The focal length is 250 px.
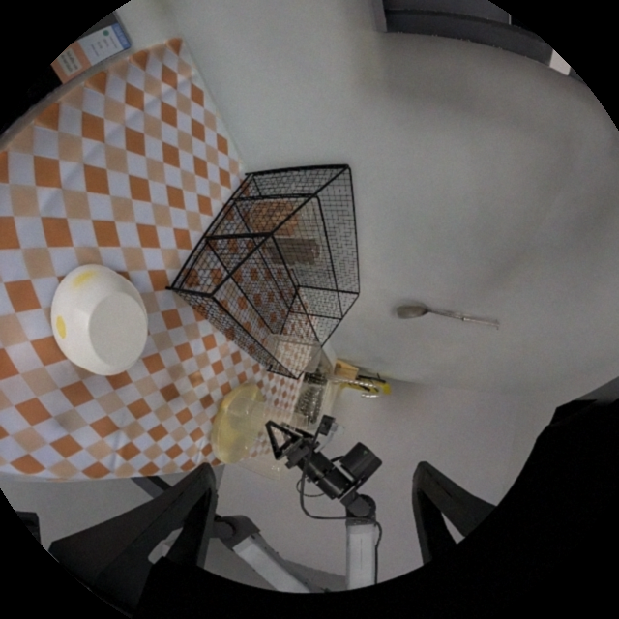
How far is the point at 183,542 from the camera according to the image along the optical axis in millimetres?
60

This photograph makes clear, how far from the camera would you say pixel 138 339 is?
0.705ft

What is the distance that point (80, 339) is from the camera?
0.15 metres

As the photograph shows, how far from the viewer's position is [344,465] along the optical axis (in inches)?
16.06

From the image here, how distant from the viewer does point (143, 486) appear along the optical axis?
391mm

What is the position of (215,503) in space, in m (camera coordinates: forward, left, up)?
(0.083, 0.043, -0.089)

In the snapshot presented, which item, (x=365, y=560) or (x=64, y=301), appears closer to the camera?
(x=64, y=301)

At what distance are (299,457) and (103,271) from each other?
16.78 inches

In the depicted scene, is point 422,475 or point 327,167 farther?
point 327,167

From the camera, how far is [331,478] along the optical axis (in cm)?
39.2

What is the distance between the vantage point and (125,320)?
0.644 ft

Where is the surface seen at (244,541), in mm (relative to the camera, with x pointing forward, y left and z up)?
(309, 124, -440)

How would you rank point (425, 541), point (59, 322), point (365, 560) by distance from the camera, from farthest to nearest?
1. point (365, 560)
2. point (59, 322)
3. point (425, 541)

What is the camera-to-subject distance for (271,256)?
1.725 feet

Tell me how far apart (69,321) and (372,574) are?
0.59m

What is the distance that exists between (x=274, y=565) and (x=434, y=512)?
1.492ft

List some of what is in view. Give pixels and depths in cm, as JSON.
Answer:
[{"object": "knife block", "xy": [350, 369], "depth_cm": 171.7}, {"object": "white bowl", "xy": [104, 334], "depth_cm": 17.4}, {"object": "black wire rack", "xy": [326, 166], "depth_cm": 38.5}, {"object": "round yellow disc", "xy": [226, 436], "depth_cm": 48.2}]

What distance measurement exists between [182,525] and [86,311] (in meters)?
0.50
